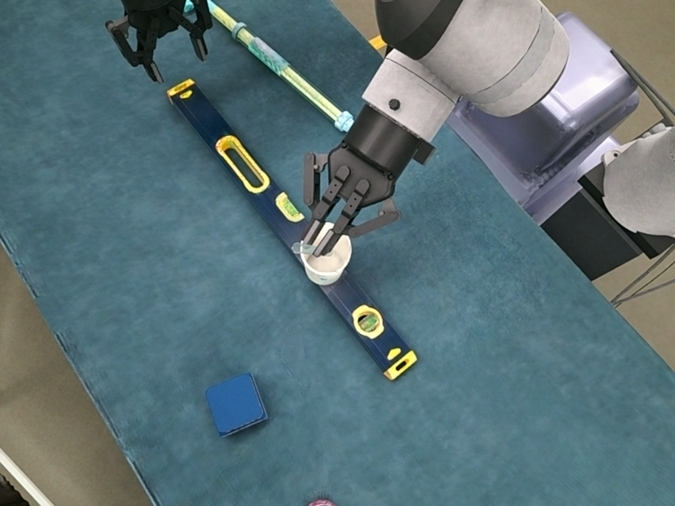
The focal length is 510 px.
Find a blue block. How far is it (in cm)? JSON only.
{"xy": [244, 400], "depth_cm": 64.4}
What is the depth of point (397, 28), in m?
0.384
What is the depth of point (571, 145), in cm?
96.0
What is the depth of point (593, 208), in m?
0.842
